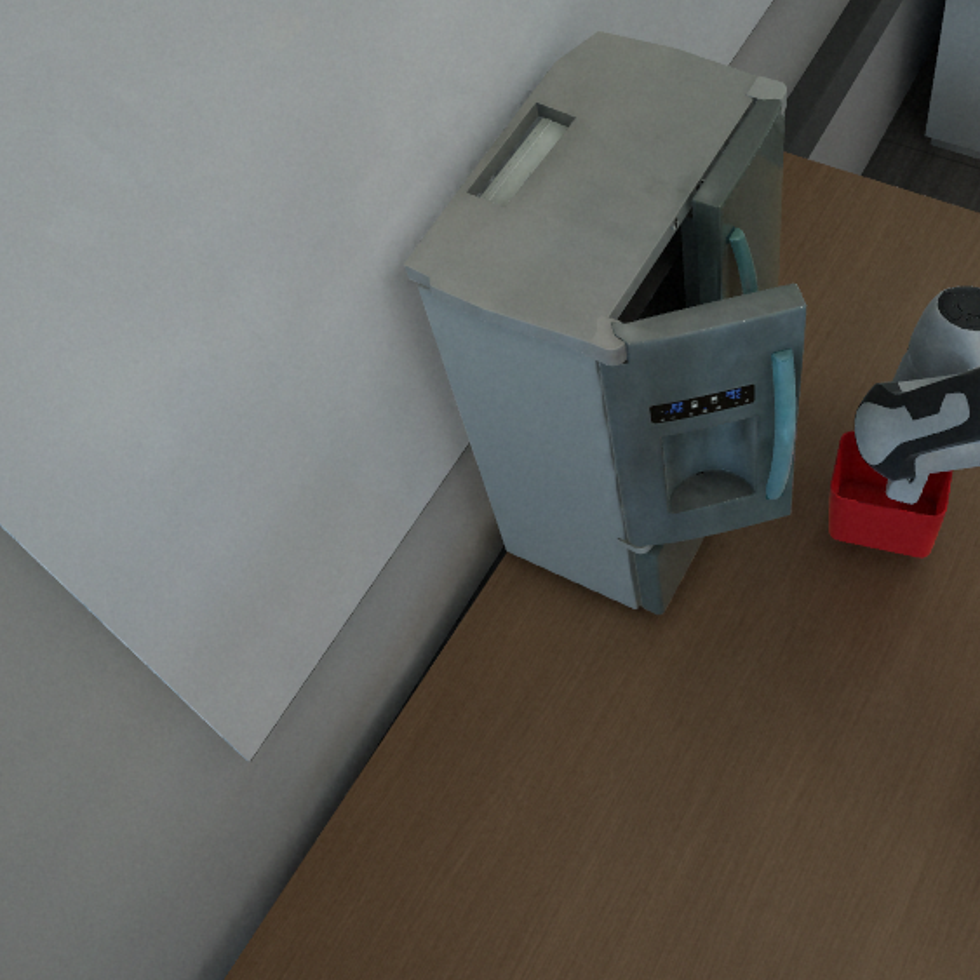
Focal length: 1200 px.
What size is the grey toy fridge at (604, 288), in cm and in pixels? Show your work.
Actual span ≈ 67.3 cm
Edges: (583, 41), (633, 609)
Span in the image = √((633 - 583)² + (609 - 41)²) = 570 px
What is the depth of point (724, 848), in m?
1.35
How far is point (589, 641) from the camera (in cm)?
150.6
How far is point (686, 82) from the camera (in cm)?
125.6
